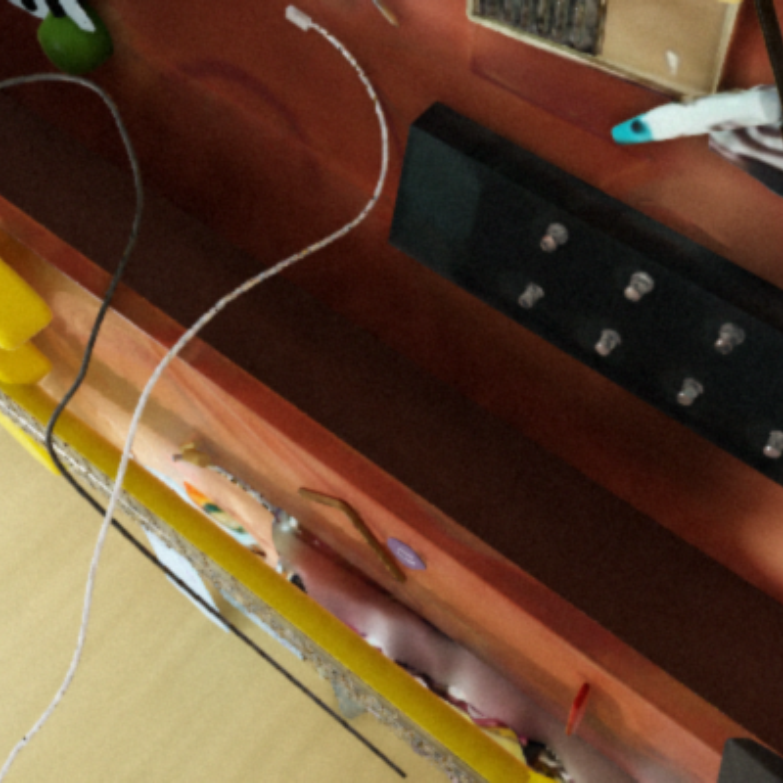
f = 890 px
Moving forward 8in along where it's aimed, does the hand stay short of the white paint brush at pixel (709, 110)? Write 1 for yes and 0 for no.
1
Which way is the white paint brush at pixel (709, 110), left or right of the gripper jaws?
right
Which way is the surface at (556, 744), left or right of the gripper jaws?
right
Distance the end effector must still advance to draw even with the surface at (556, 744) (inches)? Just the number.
12.9
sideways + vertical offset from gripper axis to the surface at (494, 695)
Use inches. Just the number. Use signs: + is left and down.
[-2.8, 10.1]
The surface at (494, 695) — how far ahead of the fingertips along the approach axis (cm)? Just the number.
34.5
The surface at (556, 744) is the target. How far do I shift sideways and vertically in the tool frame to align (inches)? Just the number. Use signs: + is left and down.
[-4.1, 10.8]
